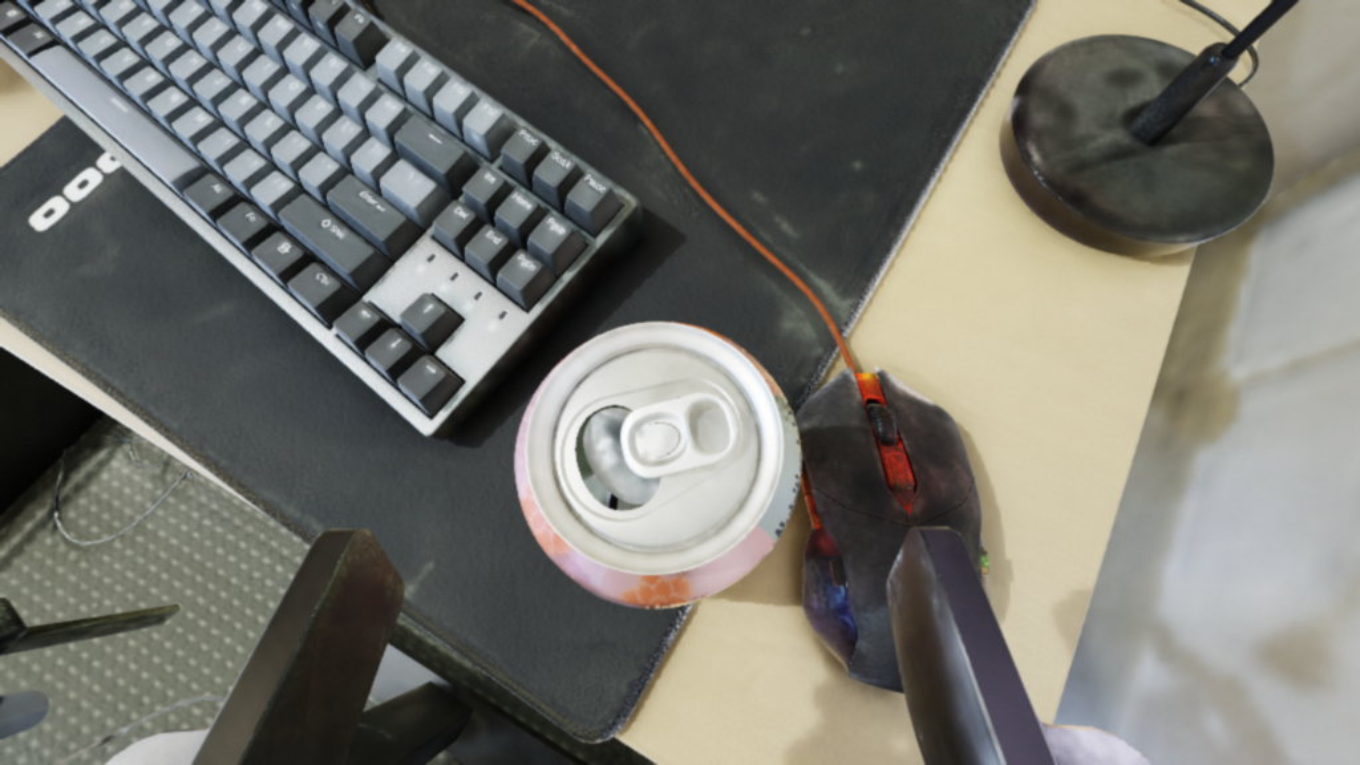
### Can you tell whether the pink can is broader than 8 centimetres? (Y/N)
N

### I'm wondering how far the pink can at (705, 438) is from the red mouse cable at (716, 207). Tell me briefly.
About 17.6 centimetres apart.

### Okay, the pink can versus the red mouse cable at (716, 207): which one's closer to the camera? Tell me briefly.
Looks like the pink can.

